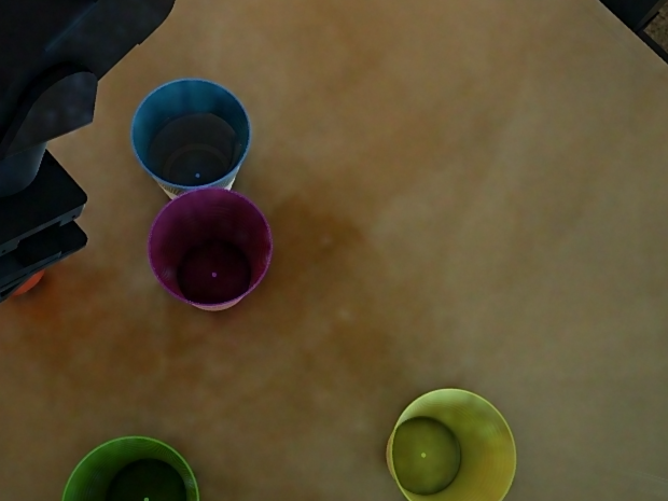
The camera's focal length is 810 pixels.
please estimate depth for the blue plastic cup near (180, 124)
55.6 cm
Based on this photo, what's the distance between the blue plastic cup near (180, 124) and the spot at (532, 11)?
31.1 cm
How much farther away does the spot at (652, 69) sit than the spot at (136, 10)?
29.4 cm
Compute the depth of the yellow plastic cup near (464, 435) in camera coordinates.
55.3 cm
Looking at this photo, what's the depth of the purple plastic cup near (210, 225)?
56.1 cm
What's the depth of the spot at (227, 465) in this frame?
54.7 cm
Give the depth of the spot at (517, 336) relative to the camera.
59.3 cm
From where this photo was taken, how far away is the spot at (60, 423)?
54.2 cm
